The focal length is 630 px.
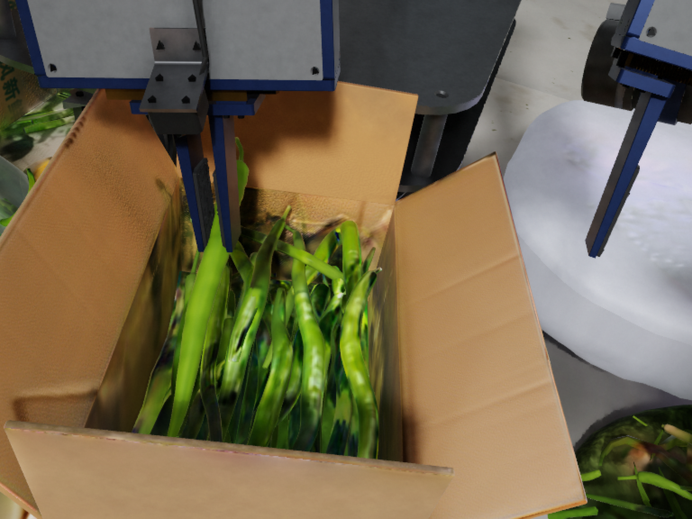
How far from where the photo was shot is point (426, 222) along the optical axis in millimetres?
491

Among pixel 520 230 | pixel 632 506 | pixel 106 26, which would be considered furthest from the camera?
pixel 520 230

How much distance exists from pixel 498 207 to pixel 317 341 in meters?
0.161

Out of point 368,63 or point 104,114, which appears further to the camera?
point 368,63

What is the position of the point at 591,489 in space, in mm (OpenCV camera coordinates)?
(267, 250, 670)

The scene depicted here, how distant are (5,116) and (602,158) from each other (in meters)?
0.904

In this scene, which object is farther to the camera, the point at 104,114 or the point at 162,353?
the point at 162,353

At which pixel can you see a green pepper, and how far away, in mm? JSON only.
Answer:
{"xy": [350, 331], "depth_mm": 451}

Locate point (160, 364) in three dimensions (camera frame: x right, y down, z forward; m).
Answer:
(-0.148, 0.084, 0.519)

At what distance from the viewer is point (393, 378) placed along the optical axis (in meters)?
0.426

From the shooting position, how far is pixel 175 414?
0.326 m

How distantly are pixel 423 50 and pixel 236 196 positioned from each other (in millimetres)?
301

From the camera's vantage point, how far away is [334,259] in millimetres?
579

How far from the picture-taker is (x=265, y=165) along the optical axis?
1.692ft

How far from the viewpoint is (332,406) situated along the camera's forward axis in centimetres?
49.9

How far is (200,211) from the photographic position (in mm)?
380

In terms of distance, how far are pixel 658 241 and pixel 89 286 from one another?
0.625 meters

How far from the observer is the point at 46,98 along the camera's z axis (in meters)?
1.104
